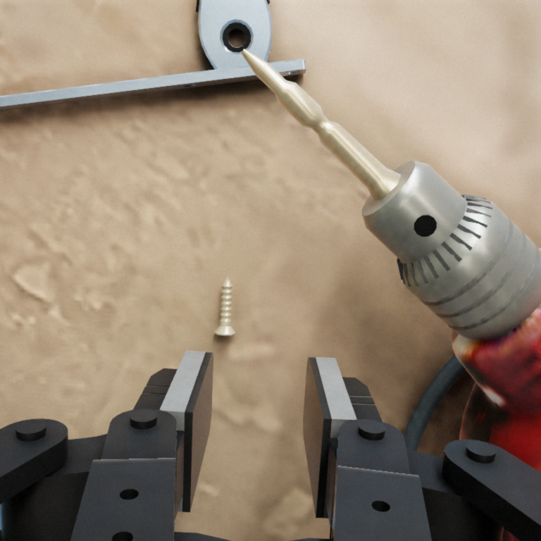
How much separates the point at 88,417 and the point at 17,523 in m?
0.108

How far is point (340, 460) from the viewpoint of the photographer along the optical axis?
10.2cm

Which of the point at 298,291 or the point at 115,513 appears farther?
the point at 298,291

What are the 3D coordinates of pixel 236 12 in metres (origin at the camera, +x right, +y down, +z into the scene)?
(-0.010, -0.074, 0.174)

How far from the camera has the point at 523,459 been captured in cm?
15.4

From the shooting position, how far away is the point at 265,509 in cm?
21.8

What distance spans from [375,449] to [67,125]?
136mm

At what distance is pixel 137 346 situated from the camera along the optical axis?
203 mm

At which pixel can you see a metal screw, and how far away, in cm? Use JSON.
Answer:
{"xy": [227, 293], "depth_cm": 19.5}

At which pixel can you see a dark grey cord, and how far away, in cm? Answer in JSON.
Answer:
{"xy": [424, 409], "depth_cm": 20.3}

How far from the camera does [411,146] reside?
0.189 meters

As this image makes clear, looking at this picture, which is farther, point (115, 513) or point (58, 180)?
point (58, 180)

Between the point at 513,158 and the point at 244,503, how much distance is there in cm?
14.9

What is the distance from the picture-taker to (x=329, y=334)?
7.99 inches

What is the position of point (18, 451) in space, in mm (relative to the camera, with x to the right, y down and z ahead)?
(-41, 30, 99)

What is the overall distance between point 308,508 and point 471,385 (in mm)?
73

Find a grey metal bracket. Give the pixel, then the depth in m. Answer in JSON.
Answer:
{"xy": [220, 26], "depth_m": 0.175}

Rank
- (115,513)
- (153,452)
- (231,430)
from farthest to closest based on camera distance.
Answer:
(231,430) > (153,452) > (115,513)

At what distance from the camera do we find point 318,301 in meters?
0.200

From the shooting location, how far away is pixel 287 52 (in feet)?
0.598
